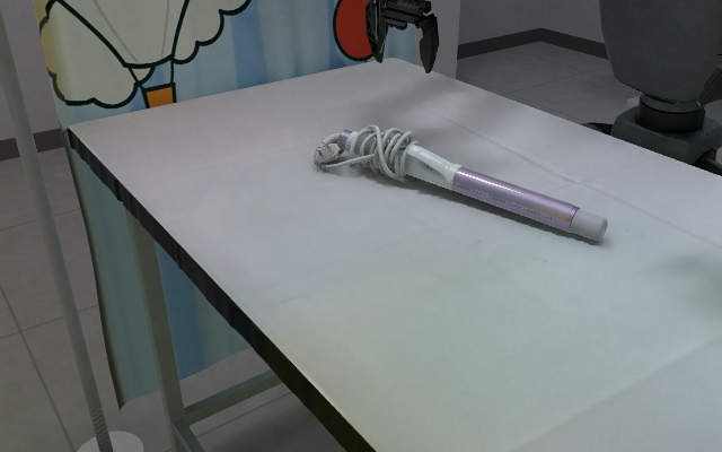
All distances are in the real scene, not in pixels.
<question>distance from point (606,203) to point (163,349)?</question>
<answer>77.0 centimetres</answer>
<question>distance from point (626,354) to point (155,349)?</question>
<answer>84.7 centimetres</answer>
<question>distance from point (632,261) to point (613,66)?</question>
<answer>41.1 centimetres</answer>
